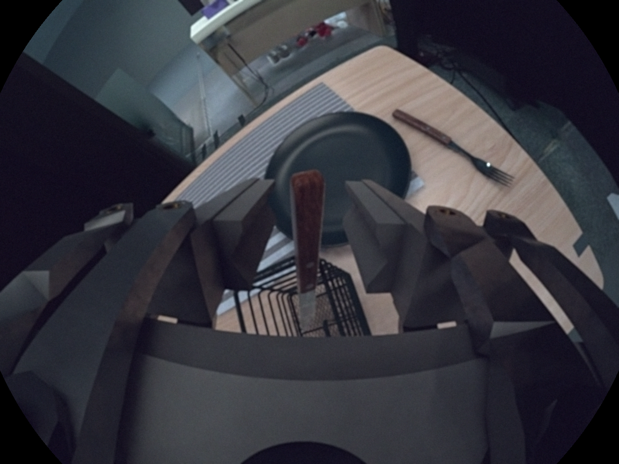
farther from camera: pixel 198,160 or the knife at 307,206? Farther: pixel 198,160
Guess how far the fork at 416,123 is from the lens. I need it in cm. 28.6 centimetres or so.
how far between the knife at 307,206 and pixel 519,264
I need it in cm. Looks like 26.8 centimetres.
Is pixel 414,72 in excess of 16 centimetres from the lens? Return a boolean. true
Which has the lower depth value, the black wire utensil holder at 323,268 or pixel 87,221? The black wire utensil holder at 323,268 sits closer.
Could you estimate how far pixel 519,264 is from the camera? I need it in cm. Around 19.5 centimetres.
